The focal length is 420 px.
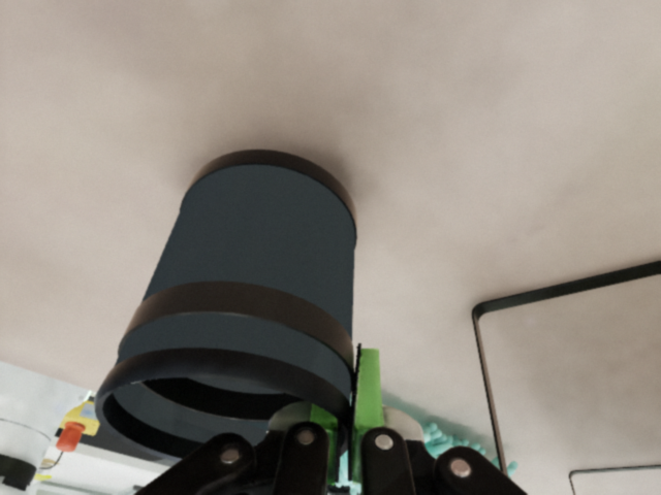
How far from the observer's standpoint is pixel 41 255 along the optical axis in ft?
0.866

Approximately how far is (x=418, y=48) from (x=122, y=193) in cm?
16.1

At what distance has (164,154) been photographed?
0.652 feet

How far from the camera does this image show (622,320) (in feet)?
0.895

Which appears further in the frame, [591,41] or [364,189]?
[364,189]

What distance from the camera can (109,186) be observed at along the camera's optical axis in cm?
21.6

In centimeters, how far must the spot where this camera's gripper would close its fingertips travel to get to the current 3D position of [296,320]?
4.3

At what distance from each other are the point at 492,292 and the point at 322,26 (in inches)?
7.25

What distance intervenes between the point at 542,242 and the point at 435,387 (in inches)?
7.44

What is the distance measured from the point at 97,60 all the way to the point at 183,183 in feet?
0.209

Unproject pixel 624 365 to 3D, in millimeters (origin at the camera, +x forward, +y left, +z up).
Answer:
(316, -220, -89)

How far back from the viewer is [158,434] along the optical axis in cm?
15.3

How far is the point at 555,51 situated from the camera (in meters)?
0.152

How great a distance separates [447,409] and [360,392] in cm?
31.3

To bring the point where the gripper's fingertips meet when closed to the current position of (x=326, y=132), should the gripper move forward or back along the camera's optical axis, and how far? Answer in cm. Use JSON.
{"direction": "forward", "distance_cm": 3.0}

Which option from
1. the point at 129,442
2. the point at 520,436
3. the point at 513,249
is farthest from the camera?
the point at 520,436

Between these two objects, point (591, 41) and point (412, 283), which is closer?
point (591, 41)

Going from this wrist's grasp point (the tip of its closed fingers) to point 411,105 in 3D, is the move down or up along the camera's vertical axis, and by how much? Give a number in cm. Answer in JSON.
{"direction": "up", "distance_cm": 10.2}

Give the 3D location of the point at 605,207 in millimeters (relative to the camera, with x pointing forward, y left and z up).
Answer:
(204, -133, 19)

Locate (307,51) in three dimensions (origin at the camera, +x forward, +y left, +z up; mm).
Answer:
(158, 9, 74)

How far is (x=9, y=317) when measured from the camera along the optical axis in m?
0.326

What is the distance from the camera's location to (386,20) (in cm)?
14.8

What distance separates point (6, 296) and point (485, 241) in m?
0.328

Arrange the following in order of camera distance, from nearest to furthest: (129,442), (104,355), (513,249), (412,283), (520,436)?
(129,442) < (513,249) < (412,283) < (104,355) < (520,436)

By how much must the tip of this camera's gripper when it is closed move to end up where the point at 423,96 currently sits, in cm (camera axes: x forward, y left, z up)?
(1.5, -3.1, 10.5)

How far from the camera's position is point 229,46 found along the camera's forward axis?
0.159 meters
